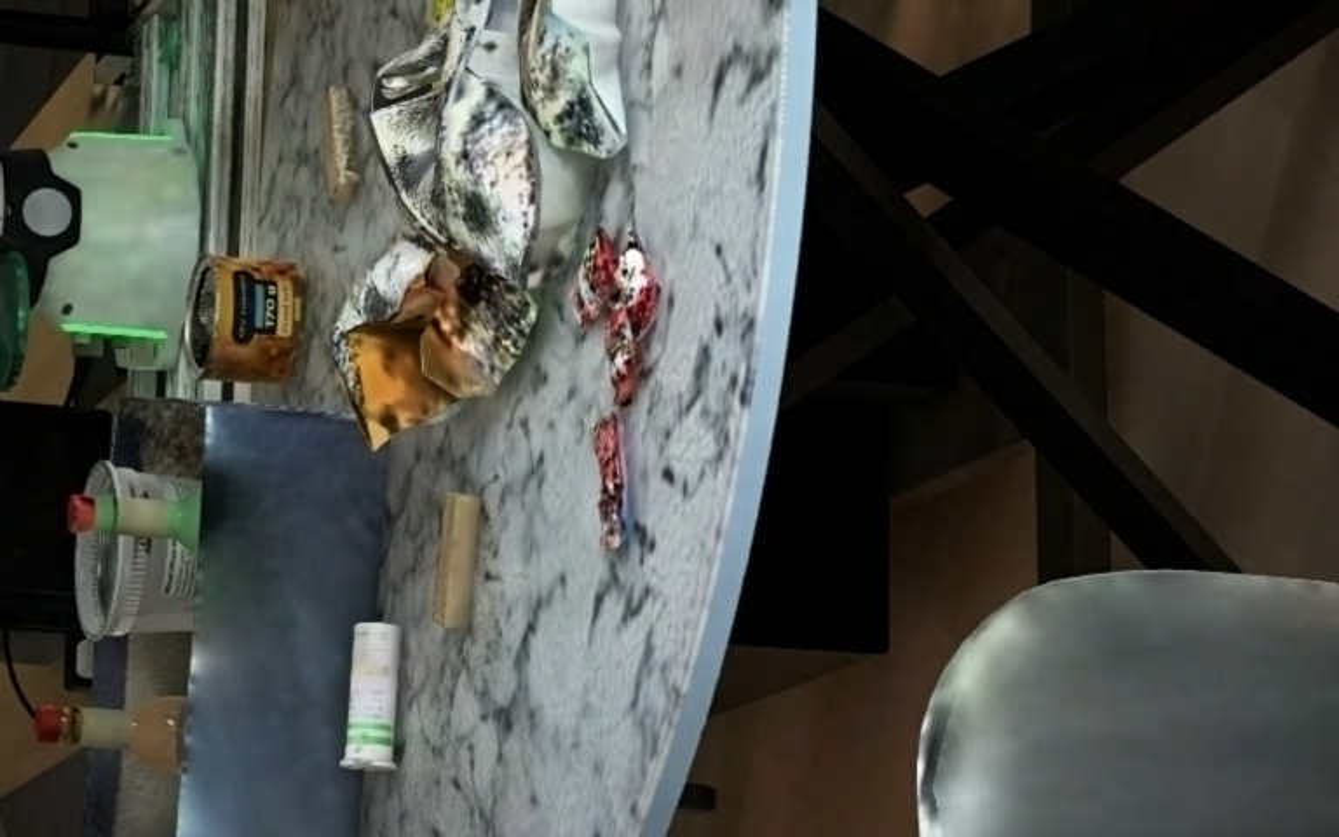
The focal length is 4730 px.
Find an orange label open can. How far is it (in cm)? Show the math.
Pixel: (236, 319)
Edges: (241, 383), (249, 259)
Span in the image = √((249 − 241)² + (383 − 259)²) = 124 px
True span ≈ 8.3 cm
Distance from the camera = focal length × true span ÷ span in the image = 4730 × 8.3 ÷ 124 = 316.6 cm
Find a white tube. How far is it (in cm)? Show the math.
Pixel: (379, 691)
Edges: (369, 744), (378, 622)
Span in the image = √((378 − 369)² + (744 − 622)²) = 122 px
True span ≈ 7.4 cm
Distance from the camera = focal length × true span ÷ span in the image = 4730 × 7.4 ÷ 122 = 286.9 cm
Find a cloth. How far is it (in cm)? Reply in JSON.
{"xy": [480, 60], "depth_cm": 259.7}
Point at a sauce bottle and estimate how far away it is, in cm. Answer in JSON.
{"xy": [156, 722], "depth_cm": 299.2}
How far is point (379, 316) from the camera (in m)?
2.706
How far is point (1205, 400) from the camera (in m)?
3.554
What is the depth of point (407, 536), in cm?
286.7
